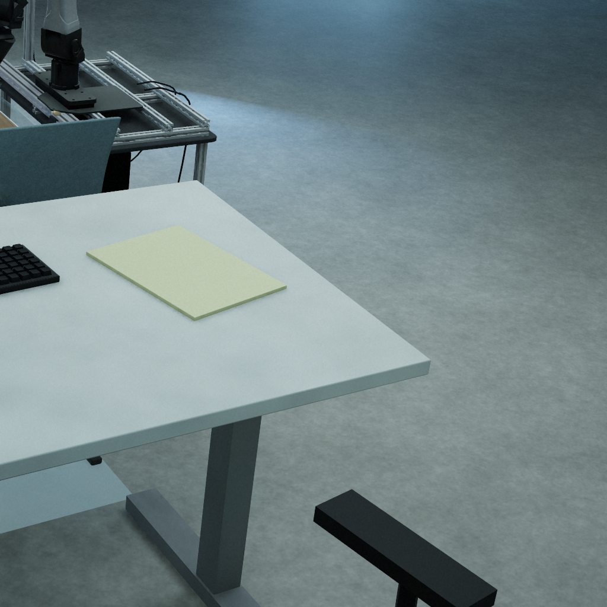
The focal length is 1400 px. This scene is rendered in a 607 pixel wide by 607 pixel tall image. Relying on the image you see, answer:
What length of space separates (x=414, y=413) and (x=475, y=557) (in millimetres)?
565

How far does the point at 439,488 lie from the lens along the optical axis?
10.454 feet

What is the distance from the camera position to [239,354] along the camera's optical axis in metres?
2.16

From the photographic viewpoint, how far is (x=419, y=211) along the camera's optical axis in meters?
4.59

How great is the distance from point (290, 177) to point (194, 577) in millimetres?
2195

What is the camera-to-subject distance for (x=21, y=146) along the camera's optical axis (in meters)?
2.68

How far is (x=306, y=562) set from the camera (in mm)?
2888

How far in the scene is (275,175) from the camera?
471.6cm

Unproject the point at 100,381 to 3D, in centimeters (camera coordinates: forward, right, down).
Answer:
(204.3, -29.6, 11.4)

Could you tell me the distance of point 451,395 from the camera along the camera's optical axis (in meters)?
3.56

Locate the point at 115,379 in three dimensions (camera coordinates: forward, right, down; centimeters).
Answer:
(205.4, -27.6, 11.1)

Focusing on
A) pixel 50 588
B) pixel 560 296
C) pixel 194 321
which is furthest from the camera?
pixel 560 296

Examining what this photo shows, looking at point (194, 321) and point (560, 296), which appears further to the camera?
point (560, 296)

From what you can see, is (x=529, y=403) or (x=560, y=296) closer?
(x=529, y=403)

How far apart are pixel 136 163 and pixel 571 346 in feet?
5.34

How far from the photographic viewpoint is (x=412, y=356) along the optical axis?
7.294 ft

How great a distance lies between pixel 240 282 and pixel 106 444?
526 millimetres

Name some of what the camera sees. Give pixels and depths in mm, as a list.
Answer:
- black keyboard (14,267): 2292 mm
